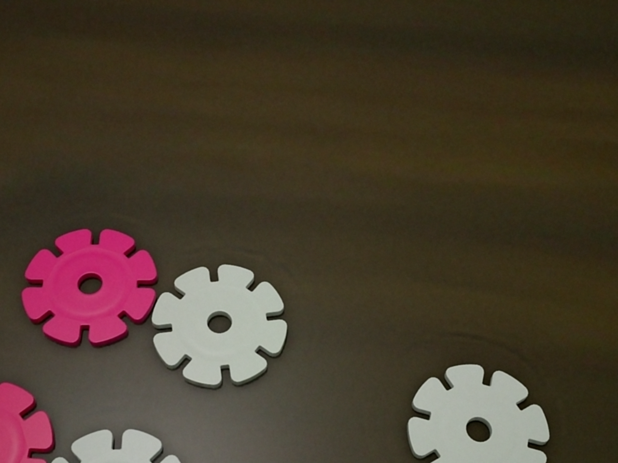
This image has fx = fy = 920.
> Is distance camera to the white snowflake block @ (x=238, y=340) smaller than 400 millimeters? (Y/N)
Y
> Tell me the distance from the viewpoint to the pink snowflake block @ (x=138, y=301). [mm] Tell me briefly.
The camera sees the pink snowflake block @ (x=138, y=301) at a depth of 220 millimeters.
> quick q: pixel (x=286, y=279) under 130 millimeters from the cam? (Y/N)
N
